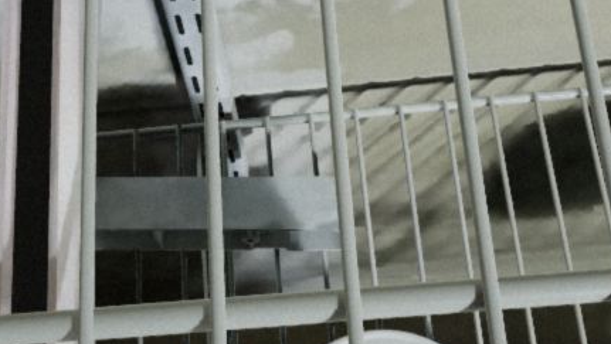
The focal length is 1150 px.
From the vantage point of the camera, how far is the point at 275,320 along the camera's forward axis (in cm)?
21.6

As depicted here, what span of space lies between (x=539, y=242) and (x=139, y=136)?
1.390 ft

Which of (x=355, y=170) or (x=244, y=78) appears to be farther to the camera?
(x=355, y=170)

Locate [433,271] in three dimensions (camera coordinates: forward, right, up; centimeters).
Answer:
(100.9, 11.0, -8.6)

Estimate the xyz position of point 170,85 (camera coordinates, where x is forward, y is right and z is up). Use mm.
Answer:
(675, -80, 51)

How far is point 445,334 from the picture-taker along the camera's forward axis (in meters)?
1.19

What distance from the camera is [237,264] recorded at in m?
0.96

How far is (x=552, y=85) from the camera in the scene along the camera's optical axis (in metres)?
0.72

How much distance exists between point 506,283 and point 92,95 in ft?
0.30

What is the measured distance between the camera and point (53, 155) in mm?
242

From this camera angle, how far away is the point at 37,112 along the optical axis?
254 millimetres

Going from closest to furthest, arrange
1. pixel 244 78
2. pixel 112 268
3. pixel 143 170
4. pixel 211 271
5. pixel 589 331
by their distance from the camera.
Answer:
pixel 211 271 → pixel 244 78 → pixel 143 170 → pixel 112 268 → pixel 589 331

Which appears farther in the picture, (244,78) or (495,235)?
(495,235)

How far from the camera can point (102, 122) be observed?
2.328 ft

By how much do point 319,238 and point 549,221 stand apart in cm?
35.0

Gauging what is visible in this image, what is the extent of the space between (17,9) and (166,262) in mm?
688

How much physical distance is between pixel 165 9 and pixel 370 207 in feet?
1.10

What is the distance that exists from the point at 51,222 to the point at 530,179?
0.65 m

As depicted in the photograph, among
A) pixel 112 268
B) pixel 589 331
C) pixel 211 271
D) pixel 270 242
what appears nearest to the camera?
pixel 211 271

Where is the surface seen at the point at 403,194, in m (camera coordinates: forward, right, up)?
(0.852, 0.071, -0.017)

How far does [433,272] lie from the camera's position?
1.01 m

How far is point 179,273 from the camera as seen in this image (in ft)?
3.17

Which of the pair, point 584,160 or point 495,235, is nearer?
point 584,160
